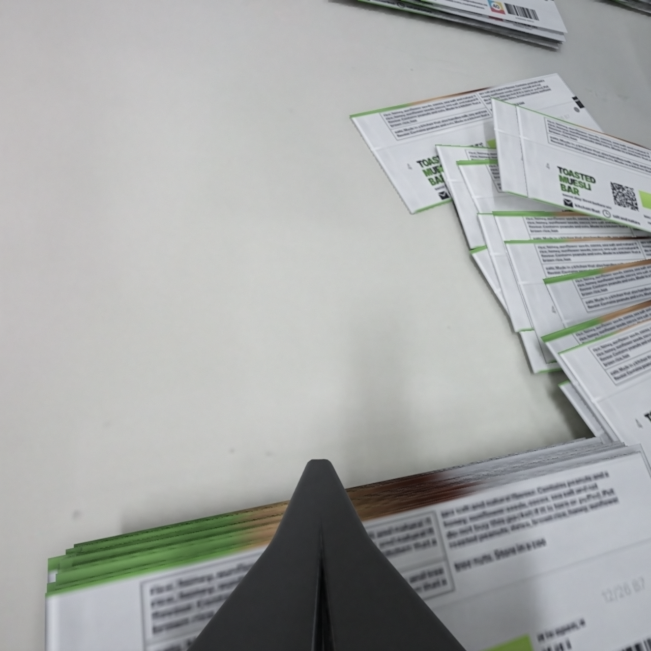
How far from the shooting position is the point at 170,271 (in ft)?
0.727

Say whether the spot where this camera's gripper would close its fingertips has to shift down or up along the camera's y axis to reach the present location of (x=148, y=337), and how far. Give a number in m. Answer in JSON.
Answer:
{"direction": "up", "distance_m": 0.031}

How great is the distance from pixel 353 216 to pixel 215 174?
0.262 ft

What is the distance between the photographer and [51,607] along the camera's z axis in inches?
4.55

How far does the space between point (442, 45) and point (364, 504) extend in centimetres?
34.7

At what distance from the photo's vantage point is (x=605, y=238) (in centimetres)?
30.9

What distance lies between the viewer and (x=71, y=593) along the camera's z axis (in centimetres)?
11.8

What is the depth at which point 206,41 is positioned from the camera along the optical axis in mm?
285

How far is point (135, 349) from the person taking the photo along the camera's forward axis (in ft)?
0.667

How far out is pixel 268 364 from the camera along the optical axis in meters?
0.218

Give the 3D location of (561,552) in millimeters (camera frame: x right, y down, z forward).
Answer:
(82, 79, 160)

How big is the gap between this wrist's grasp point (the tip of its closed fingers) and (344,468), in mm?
104

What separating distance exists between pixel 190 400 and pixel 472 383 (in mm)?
144

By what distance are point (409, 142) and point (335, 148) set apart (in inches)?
2.07

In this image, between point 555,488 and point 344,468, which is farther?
point 344,468

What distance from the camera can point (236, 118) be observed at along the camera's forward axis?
0.882 feet

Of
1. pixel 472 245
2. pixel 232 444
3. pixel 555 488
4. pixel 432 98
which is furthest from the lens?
pixel 432 98

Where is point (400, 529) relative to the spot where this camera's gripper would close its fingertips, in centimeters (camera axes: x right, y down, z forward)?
(2.5, 2.8, 3.8)

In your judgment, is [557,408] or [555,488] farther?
[557,408]

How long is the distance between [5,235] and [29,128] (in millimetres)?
62

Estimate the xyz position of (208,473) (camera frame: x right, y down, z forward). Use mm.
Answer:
(-49, 62, 193)

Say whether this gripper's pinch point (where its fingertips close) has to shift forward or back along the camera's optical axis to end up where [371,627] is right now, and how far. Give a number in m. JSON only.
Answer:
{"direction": "back", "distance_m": 0.055}

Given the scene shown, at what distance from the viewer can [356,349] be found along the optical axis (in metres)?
0.234

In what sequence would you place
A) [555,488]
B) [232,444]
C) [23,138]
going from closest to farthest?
[555,488] → [232,444] → [23,138]

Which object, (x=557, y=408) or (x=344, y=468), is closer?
(x=344, y=468)

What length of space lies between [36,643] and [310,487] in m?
0.139

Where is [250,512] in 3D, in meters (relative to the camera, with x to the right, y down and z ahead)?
(-0.025, 0.063, 0.156)
